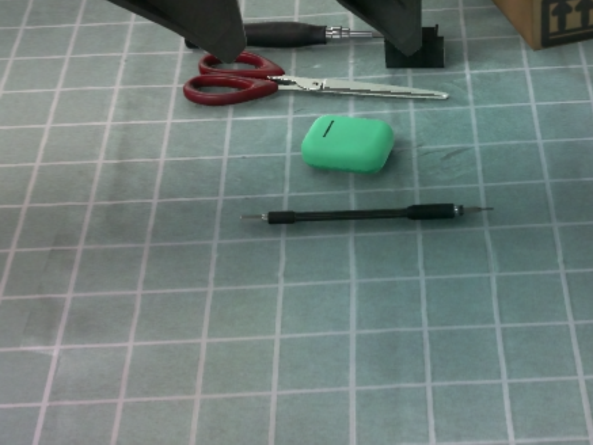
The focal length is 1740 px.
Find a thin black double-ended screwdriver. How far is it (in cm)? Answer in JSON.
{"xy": [376, 213], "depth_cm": 100.3}
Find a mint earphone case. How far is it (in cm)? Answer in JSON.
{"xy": [346, 148], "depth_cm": 104.3}
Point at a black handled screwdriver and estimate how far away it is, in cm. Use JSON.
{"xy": [277, 34], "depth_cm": 117.9}
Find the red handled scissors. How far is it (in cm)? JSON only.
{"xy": [257, 78], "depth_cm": 114.7}
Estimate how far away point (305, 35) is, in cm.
118.0
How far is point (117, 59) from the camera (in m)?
1.185
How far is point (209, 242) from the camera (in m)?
0.997
